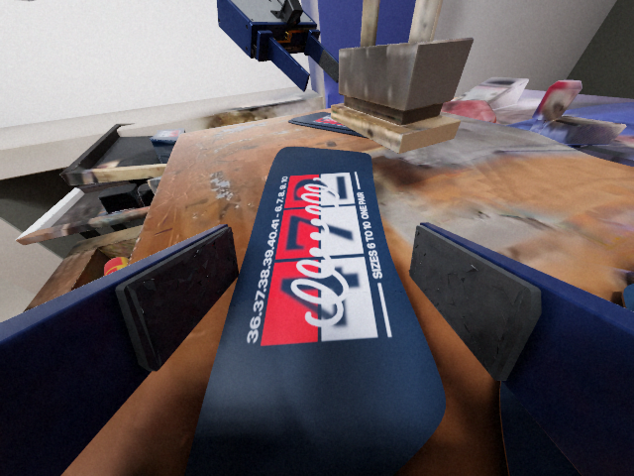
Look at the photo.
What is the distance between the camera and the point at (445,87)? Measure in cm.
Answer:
It's 12.8 centimeters away.
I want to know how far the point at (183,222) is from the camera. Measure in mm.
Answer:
Roughly 172 millimeters from the viewpoint.
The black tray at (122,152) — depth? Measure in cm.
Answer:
Around 85.4 centimeters.
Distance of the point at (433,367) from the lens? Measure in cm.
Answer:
Estimated at 6.9 centimeters.
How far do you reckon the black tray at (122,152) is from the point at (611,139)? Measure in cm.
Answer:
Approximately 140.4 centimeters.
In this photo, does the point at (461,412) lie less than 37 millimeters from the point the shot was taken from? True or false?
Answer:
False.
